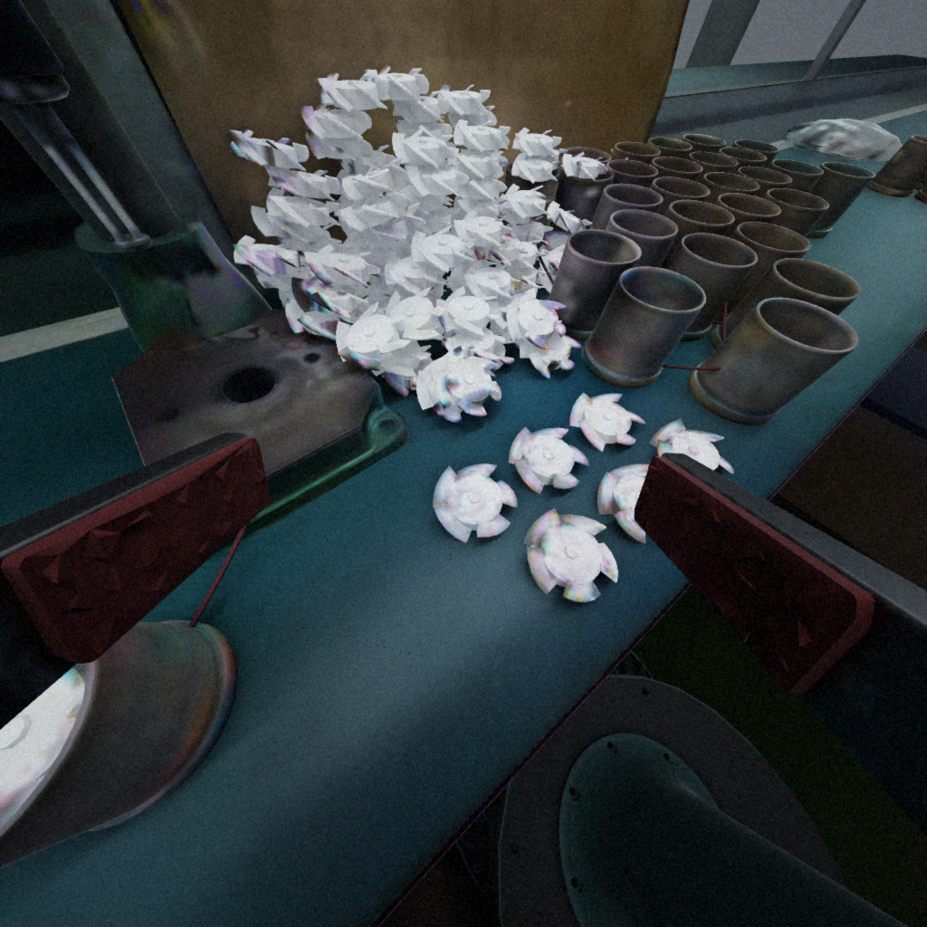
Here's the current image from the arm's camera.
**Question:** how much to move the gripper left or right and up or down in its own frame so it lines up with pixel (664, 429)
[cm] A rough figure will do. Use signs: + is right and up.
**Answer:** (14, -3)

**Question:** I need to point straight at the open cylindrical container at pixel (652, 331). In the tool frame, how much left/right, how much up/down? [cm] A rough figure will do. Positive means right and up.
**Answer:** (13, 3)

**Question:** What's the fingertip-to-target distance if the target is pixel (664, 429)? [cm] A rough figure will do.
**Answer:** 20

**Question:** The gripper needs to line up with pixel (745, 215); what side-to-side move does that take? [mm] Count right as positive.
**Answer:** 263

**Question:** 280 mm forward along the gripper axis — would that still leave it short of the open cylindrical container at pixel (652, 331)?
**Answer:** No.

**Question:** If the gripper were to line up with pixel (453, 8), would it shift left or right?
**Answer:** left

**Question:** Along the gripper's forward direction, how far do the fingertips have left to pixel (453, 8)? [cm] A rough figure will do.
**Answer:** 34

